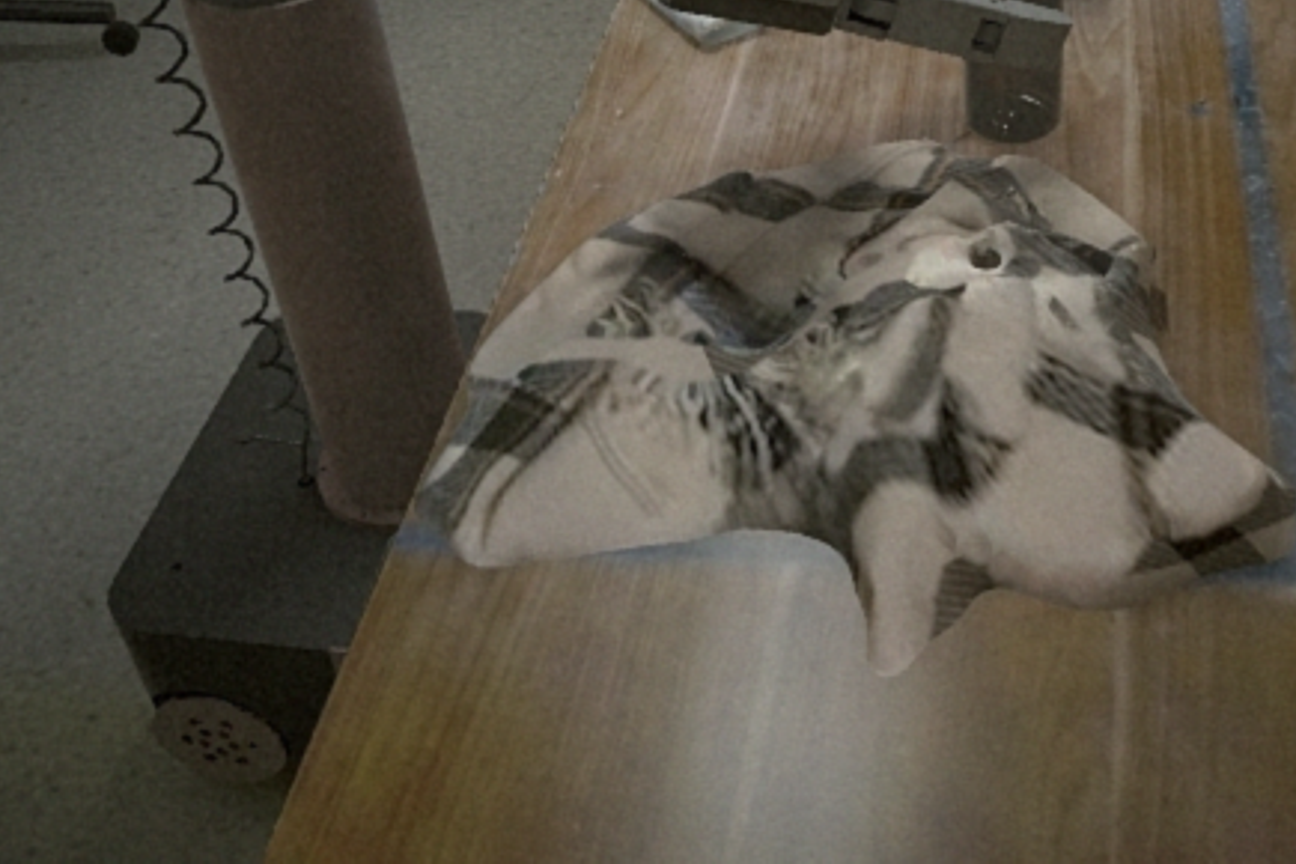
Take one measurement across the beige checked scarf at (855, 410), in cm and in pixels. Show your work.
Real size ≈ 41.5 cm
Opposite edges: (435, 532), (1152, 325)
Apparent size = √((1152 − 435)² + (532 − 325)²) = 746 px
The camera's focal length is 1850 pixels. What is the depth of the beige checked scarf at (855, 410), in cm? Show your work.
Distance from the camera = focal length × real size / apparent size = 1850 × 41.5 / 746 = 102.9 cm
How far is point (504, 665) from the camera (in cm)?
93.2
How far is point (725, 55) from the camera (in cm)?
136.5
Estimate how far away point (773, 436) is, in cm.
102.0
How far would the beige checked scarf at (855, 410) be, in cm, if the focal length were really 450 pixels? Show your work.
Distance from the camera = focal length × real size / apparent size = 450 × 41.5 / 746 = 25.0 cm
